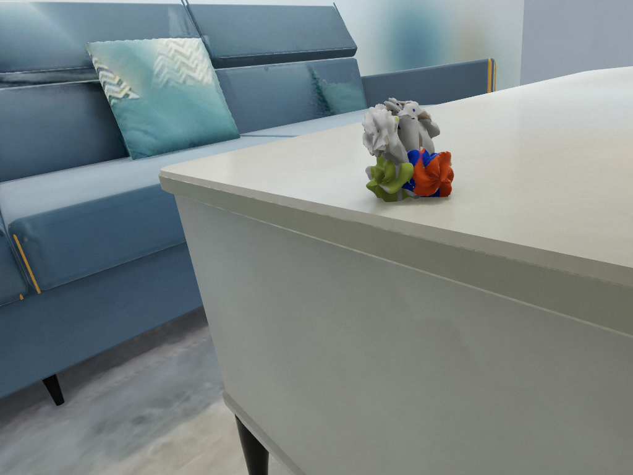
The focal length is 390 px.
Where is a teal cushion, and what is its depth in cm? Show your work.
Pixel: (187, 96)
Opposite edges: (143, 39), (185, 148)
Apparent size = sqrt((185 - 143)**2 + (148 - 39)**2) = 117 px
Actual size ~ 37.0 cm
Distance from the camera = focal length * actual size / apparent size = 390 * 37.0 / 117 = 123.3 cm
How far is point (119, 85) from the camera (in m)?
1.21
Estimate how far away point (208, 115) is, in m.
1.34
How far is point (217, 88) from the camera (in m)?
1.39
